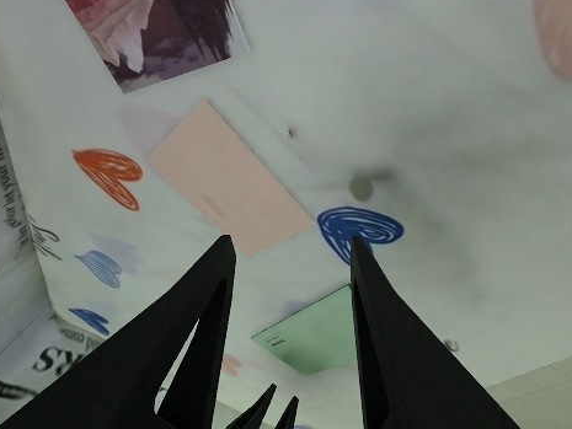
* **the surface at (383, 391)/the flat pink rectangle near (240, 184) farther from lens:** flat pink rectangle near (240, 184)
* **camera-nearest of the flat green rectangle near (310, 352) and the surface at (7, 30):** surface at (7, 30)
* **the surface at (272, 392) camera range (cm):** 38.8
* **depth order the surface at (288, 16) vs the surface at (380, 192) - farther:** surface at (380, 192)
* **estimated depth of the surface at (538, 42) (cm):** 16.0
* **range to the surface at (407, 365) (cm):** 6.2
